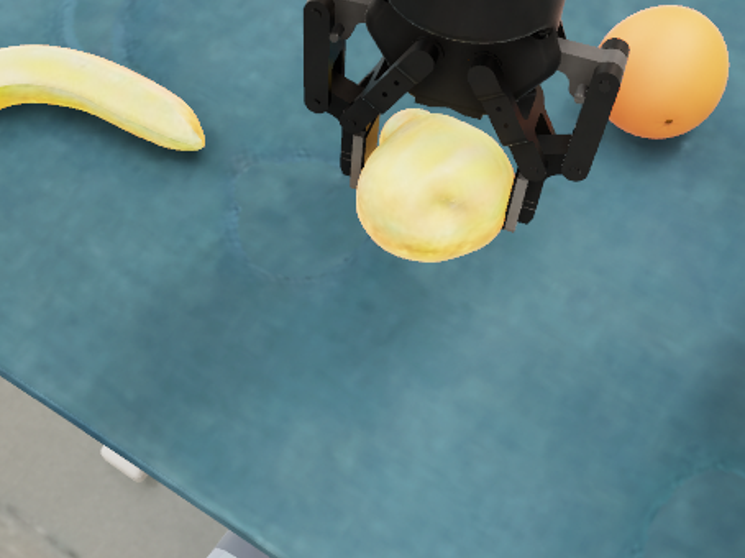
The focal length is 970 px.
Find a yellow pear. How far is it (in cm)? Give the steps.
Position in the image: (438, 187)
Opposite edges: (367, 157), (502, 224)
Size in the image = √((502 − 367)² + (224 − 157)²) = 151 px
Real size ≈ 7.2 cm
Distance = focal length × real size / size in the image = 970 × 7.2 / 151 = 46.3 cm
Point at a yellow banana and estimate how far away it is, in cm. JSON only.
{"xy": [54, 74], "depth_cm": 62.3}
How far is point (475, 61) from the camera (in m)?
0.401
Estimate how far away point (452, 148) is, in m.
0.449
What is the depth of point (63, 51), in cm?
62.2
